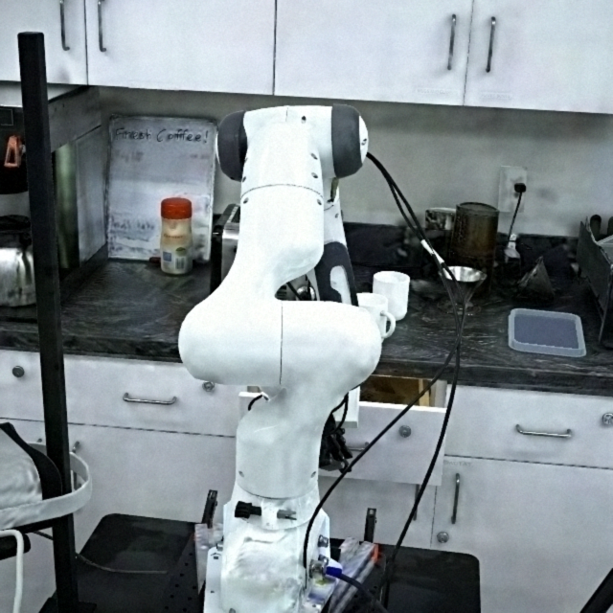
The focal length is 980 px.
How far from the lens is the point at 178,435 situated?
2061 mm

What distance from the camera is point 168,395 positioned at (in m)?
2.032

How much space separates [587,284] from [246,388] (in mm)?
917

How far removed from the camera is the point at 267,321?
1.205 metres

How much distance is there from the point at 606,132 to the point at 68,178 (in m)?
1.265

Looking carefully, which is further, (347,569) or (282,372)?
(347,569)

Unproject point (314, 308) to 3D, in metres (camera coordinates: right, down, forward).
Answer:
(0.010, 0.003, 1.224)

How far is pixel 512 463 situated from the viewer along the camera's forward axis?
2005 millimetres

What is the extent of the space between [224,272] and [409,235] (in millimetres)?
572

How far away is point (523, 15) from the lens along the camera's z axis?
1973 mm

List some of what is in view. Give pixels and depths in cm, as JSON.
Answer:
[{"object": "dark grey cone", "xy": [539, 285], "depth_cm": 225.8}, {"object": "red-lidded container", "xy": [178, 229], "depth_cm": 232.8}]

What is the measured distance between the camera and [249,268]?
1.228 metres

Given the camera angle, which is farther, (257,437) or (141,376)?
(141,376)

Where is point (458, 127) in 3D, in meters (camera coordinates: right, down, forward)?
(0.368, -0.433, 2.388)

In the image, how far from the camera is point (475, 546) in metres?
2.080

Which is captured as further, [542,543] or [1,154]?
[542,543]

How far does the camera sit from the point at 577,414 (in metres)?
1.955

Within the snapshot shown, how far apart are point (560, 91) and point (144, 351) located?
1.002 metres
